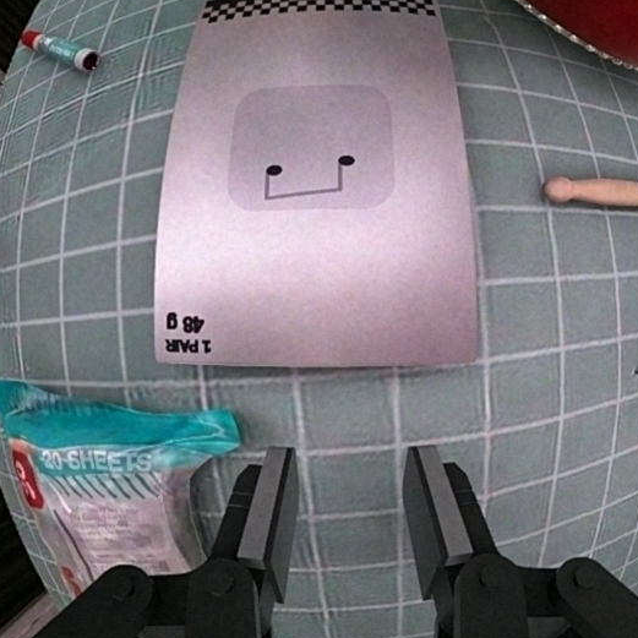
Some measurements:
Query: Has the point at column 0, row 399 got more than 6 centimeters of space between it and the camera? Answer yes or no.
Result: yes
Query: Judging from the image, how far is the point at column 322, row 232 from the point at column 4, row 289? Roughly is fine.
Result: 23 centimeters
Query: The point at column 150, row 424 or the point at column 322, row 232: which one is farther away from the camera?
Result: the point at column 150, row 424
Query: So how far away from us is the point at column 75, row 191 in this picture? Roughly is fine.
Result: 17 centimeters
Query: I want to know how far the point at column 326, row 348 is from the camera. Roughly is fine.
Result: 11 centimeters
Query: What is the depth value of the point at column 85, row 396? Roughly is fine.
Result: 17 centimeters
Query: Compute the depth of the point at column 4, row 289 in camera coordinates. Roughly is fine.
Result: 18 centimeters
